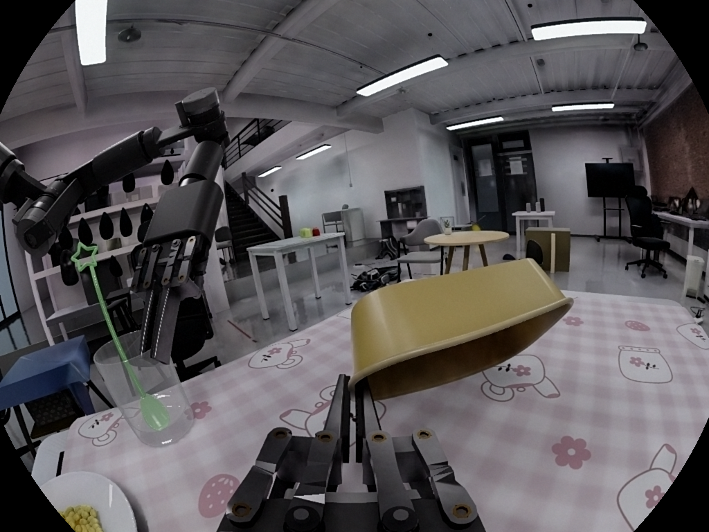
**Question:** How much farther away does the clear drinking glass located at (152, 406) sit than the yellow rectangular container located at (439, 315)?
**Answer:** 1.3 inches.

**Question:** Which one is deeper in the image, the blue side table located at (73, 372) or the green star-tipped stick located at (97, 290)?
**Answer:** The blue side table.

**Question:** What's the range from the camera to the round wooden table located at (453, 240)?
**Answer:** 64.2 inches.

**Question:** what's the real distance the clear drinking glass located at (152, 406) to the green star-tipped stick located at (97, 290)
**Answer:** 5.9 inches.

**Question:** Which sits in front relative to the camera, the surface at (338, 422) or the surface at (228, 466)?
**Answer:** The surface at (338, 422).

